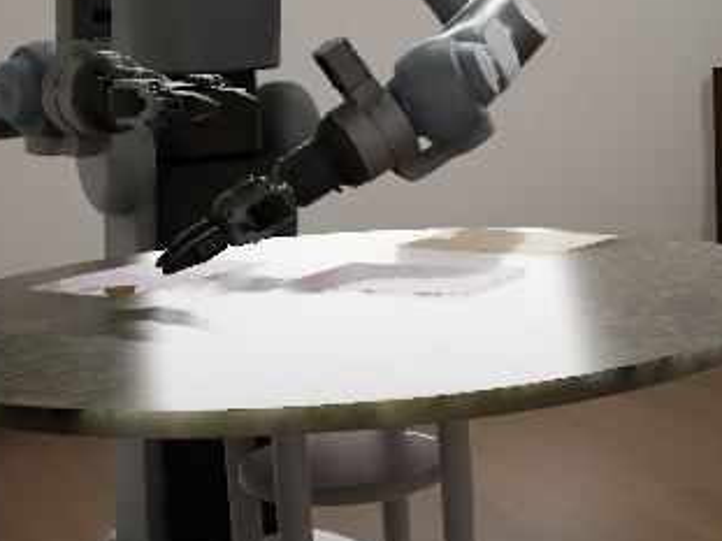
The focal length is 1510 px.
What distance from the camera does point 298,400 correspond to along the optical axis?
2.929 ft

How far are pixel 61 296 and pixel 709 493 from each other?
2010 millimetres

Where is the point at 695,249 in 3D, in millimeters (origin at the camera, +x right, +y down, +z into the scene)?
(306, -19, 1365)

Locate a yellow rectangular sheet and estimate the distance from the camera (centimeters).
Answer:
[491,244], 146.2 centimeters

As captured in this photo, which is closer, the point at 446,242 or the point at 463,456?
the point at 463,456

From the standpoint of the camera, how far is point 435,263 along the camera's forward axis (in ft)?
4.534

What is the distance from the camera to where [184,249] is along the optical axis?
1.323 meters

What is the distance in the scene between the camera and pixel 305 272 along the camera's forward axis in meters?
1.377

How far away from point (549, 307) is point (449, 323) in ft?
0.285

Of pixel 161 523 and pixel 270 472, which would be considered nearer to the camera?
pixel 270 472

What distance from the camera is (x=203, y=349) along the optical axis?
1.061 m

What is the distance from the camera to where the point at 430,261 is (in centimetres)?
139.8

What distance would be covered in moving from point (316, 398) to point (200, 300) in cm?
38.7

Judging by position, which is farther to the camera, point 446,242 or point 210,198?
point 210,198

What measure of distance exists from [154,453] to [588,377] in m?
1.012

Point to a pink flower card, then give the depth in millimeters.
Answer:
(356, 279), 1300 millimeters

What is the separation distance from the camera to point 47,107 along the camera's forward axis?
1360 mm

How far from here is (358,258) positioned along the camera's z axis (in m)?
1.441

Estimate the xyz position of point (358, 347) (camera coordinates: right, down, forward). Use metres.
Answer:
(-0.002, 0.053, 1.034)
